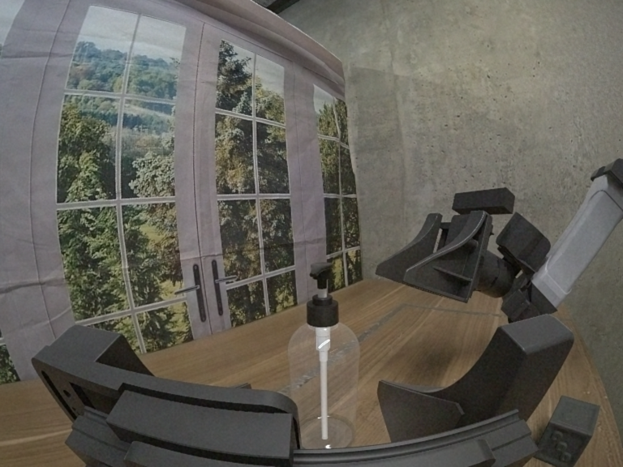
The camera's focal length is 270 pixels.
depth of the dark gray block seen at (562, 409)
approximately 15.0 cm
Identify whichever of the surface at (526, 16) and the black pump nozzle seen at (327, 306) lies farther from the camera.
the surface at (526, 16)
Estimate the real-world distance between the dark gray block seen at (562, 409) and the black pump nozzle seen at (327, 306).
approximately 28.2 cm
If I'm looking through this camera, how far away is the surface at (96, 310)?
approximately 35.7 cm
As seen in the photo, which lies farther from the camera: the surface at (234, 211) or the surface at (478, 180)?
the surface at (478, 180)
depth of the surface at (457, 352)
approximately 41.4 cm
